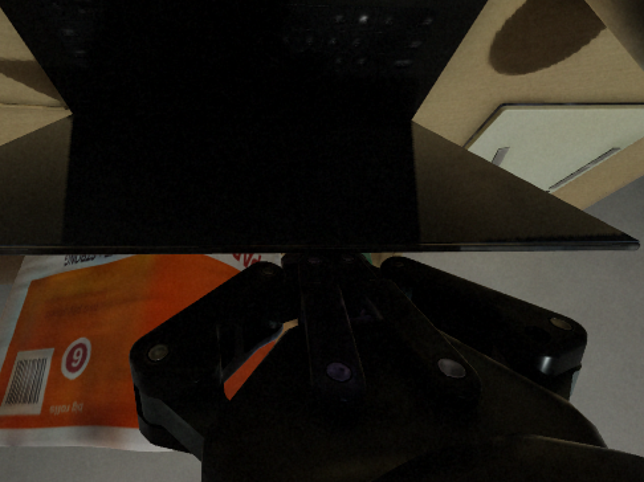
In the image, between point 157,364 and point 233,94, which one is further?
point 233,94

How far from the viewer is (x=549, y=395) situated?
0.293 feet

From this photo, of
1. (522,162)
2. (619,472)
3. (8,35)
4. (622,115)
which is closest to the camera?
(619,472)

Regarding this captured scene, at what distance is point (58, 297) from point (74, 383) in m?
0.098

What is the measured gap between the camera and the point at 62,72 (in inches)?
8.45

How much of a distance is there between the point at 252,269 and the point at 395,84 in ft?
0.813

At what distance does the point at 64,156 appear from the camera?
0.174 m

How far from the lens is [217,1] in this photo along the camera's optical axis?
188mm

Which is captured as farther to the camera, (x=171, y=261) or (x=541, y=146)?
(x=541, y=146)

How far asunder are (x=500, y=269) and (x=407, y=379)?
69.4cm

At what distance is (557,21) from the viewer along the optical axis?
0.893ft

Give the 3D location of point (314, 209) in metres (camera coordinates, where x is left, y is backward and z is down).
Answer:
(0.007, -0.155, -0.017)

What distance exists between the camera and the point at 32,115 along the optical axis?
26.9cm

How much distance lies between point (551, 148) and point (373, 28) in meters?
0.321

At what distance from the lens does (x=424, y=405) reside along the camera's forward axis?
0.081 m

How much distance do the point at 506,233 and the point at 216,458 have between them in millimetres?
143

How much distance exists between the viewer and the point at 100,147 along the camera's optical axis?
0.193m

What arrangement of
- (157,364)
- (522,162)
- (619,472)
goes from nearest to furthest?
(619,472)
(157,364)
(522,162)

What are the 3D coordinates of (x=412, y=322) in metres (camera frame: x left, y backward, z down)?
(-0.021, -0.095, 0.020)

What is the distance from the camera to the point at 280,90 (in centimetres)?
27.3

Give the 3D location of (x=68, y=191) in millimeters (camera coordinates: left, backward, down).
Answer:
(132, -140, -25)

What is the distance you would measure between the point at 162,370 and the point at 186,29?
0.774ft

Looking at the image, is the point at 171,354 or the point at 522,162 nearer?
the point at 171,354
